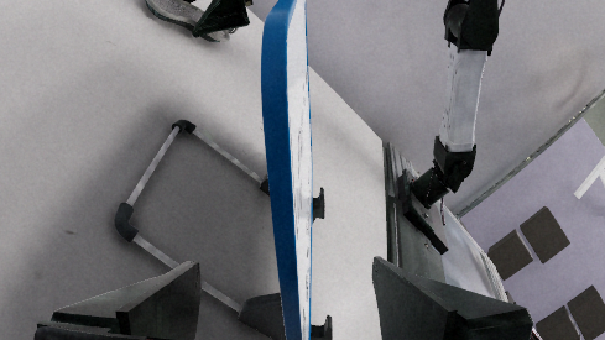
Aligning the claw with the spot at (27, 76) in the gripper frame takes 19.3 centimetres to the left and 13.7 centimetres up.
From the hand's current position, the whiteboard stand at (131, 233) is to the left.
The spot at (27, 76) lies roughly 24.8 centimetres from the fingertips.
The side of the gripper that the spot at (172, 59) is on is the left.
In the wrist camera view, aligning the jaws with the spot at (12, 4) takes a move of 25.1 centimetres to the left and 22.4 centimetres up.
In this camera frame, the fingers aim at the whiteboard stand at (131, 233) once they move up.
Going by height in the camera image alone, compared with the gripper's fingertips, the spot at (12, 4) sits higher.
